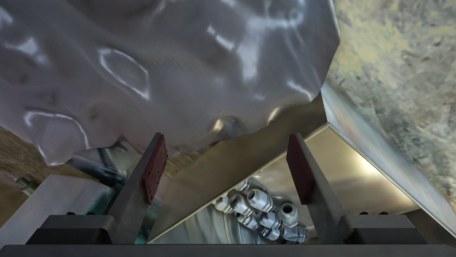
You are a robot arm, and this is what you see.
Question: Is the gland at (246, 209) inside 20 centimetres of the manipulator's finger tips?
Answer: No

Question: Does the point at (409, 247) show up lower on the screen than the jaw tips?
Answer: Yes

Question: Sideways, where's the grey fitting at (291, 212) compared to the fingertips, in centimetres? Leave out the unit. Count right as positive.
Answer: +10.9

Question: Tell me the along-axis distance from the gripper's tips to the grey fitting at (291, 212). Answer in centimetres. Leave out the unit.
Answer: 13.3

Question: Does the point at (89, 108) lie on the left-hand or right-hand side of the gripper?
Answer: left

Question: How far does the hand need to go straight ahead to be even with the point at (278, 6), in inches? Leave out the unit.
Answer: 3.8

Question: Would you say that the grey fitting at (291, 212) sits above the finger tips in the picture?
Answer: No

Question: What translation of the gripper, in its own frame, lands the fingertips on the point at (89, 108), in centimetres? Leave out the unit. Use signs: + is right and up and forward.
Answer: -20.3, -5.6, +17.5

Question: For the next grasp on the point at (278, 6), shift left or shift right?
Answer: right

